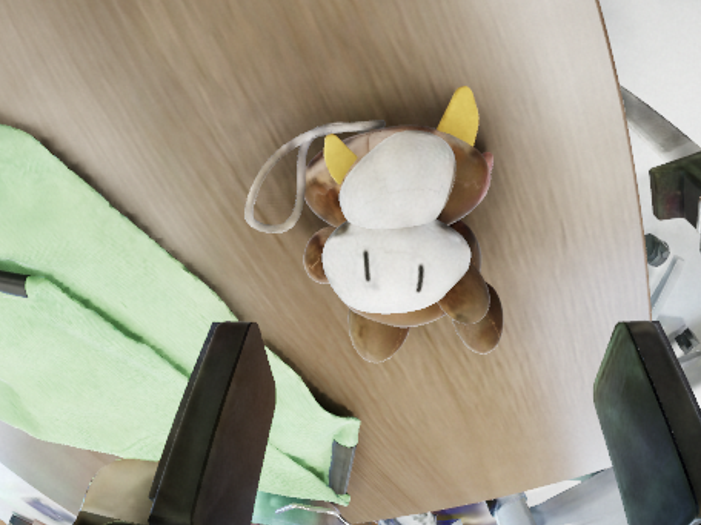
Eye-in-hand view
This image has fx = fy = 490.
How far off is pixel <515, 215> from whoever took this picture? [centimetres] 13.7 cm
How far off is pixel <148, 404> from whoever took this picture? [centimetres] 20.6 cm
How far off is pixel <180, 304> from whoever took this picture? [centimetres] 16.8 cm
How far off is pixel <577, 125> from whoever took this picture? [centimetres] 11.8 cm
How far off is pixel <687, 263> from whoever took this picture? [centimetres] 97.3 cm
How far off is pixel <73, 181> from whoever took this picture? [centimetres] 13.6 cm
